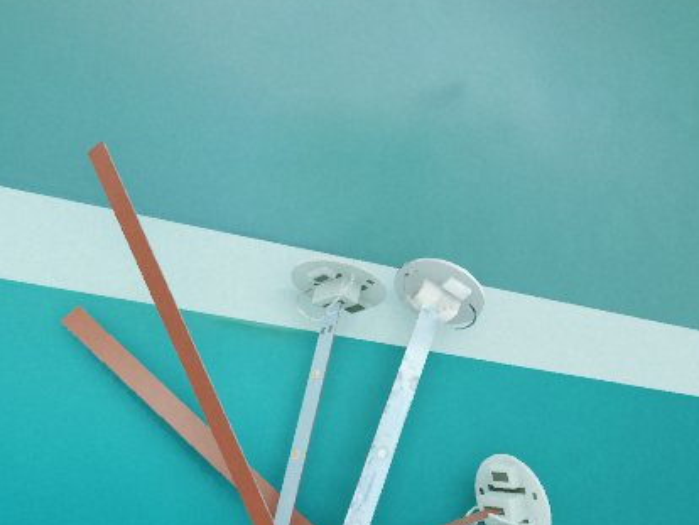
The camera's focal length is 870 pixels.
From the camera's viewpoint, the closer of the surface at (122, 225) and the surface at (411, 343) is the surface at (122, 225).
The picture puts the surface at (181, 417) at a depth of 13.0 in.
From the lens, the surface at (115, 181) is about 11.2 in away.
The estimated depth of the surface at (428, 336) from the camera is 14.9 in.
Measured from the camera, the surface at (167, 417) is 13.0 in away.
